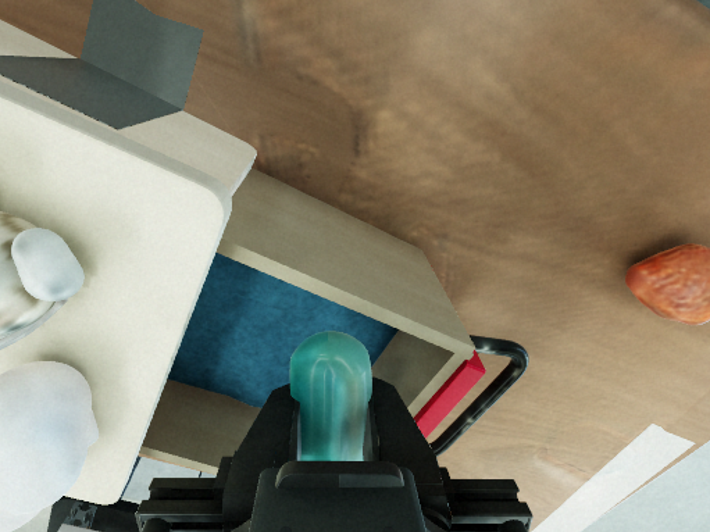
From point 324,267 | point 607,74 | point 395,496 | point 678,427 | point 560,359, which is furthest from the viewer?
point 678,427

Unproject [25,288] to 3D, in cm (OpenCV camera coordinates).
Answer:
(-7.0, 0.5, 7.3)

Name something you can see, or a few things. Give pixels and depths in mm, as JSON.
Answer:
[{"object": "plush toy", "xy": [22, 434], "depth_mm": 85}, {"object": "strawberry", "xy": [663, 288], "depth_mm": 203}]

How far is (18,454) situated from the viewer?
0.292 ft

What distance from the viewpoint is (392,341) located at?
186 mm

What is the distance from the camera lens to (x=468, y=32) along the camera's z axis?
0.166 meters

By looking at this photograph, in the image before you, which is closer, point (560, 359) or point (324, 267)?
point (324, 267)

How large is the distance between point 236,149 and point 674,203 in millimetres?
225

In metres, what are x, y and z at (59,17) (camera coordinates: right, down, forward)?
(-0.124, -0.104, 0.148)

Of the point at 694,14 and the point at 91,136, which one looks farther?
the point at 694,14

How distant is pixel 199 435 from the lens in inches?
6.65

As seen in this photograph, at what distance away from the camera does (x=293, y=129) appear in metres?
0.177

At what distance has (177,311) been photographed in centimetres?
10.2

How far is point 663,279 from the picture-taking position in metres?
0.202

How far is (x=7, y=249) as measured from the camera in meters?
0.072

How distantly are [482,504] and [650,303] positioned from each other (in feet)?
0.570

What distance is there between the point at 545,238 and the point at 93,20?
24.0 cm

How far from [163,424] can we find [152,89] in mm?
154
